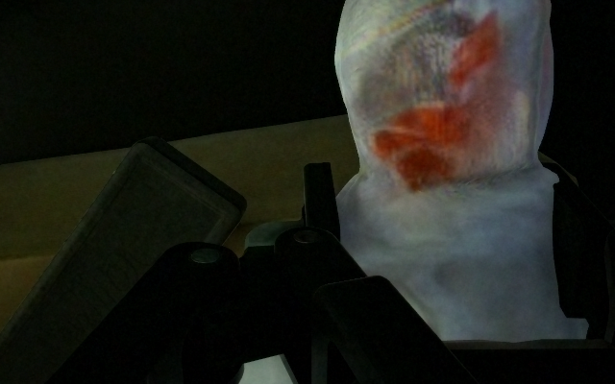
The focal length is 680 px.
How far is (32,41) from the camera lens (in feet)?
1.739

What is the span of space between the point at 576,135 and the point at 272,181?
30.3 centimetres

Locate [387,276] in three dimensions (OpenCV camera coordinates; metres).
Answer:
(0.018, 0.019, 0.150)

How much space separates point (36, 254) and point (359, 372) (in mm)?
243

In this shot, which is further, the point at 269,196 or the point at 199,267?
the point at 269,196

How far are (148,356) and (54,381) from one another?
0.041 ft

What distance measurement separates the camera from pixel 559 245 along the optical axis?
14.7 cm

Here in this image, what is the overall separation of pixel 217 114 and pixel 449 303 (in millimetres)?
425

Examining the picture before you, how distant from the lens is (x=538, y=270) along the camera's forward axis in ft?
0.482

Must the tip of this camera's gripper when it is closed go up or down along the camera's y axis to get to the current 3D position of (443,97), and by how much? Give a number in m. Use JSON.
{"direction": "up", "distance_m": 0.021}

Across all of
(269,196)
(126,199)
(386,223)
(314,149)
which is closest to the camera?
(386,223)

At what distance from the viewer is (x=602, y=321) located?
0.131 metres

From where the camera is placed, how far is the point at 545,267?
0.148 meters

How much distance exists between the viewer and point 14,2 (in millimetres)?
522

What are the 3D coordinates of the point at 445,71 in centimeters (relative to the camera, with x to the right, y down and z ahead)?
(2.9, -2.5, 14.3)

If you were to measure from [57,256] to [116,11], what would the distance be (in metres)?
0.309

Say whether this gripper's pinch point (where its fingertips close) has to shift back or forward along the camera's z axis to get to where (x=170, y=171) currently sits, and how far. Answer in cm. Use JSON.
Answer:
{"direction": "forward", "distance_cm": 8.8}

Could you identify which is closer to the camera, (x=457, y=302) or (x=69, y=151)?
(x=457, y=302)

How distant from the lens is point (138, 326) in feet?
0.330

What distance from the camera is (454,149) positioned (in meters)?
0.150

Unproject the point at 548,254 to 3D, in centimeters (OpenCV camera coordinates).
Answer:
(5.3, 1.4, 15.0)

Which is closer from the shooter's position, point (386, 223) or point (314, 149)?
point (386, 223)

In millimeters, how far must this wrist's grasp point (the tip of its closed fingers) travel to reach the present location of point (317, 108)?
378

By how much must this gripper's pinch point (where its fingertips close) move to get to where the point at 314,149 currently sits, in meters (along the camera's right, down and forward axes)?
(-0.026, -0.027, 0.257)

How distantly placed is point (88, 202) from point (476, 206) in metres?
0.288

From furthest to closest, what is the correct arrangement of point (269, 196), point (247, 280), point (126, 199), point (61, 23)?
point (61, 23) > point (269, 196) > point (126, 199) > point (247, 280)

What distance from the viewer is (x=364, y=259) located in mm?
148
